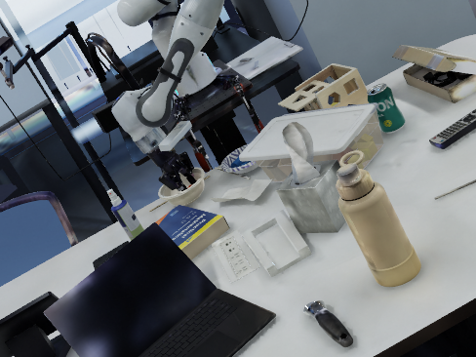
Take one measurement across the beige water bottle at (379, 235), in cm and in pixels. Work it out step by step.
Real size ≈ 8.9 cm
Opposite edges: (358, 247), (401, 225)
Size in the image = √((401 − 358)² + (247 − 225)²) = 48 px
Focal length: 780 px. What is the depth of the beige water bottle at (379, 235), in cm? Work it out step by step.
Depth = focal length × real size / size in the image = 780 × 8.9 / 48 = 144.6 cm
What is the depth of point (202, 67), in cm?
252.5
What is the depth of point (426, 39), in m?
3.45
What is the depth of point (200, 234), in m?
2.02
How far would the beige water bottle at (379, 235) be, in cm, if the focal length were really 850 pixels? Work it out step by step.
Depth = focal length × real size / size in the image = 850 × 8.9 / 48 = 157.6 cm
